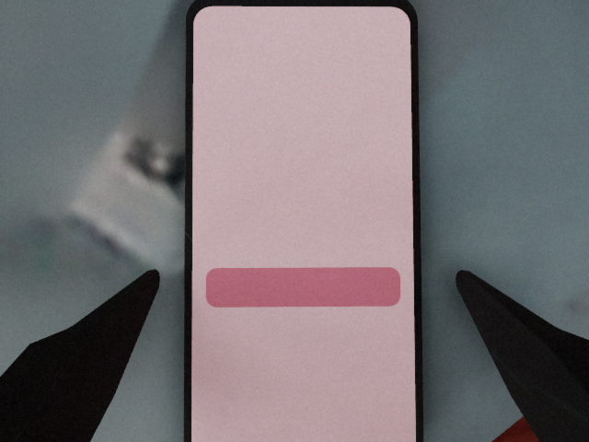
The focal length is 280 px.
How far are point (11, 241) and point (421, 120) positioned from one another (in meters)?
0.169

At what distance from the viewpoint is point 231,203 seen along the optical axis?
0.332 ft

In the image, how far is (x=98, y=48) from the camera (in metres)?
0.112

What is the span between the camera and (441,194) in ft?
0.366

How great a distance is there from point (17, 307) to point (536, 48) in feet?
0.757

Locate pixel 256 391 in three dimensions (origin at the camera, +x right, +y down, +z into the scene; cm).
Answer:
(-1.4, 6.1, 10.0)

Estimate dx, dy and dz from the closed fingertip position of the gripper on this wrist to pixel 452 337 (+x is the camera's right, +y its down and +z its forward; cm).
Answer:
(5.8, 3.4, 0.4)

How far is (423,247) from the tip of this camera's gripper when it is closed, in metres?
0.047

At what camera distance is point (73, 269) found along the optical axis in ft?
0.359

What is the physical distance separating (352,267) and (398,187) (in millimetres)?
34

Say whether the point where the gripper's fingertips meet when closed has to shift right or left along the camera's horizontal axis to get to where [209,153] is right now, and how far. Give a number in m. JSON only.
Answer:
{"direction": "left", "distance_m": 0.036}

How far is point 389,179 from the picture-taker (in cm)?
10.2

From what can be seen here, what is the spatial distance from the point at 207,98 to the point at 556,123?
0.452 ft

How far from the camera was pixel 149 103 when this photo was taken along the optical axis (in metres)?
0.111

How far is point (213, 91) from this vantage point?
0.102 meters

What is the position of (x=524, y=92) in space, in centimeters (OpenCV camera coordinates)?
(9.3, -5.2, 11.3)

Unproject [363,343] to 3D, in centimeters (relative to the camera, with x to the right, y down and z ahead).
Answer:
(2.5, 4.4, 10.0)

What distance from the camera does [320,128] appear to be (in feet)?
0.335

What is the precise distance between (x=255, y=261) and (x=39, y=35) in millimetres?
125

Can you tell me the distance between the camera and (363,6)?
103 mm

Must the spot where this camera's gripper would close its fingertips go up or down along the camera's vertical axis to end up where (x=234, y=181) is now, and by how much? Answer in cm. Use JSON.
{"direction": "up", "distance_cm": 2.6}

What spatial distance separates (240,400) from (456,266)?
9.6 centimetres
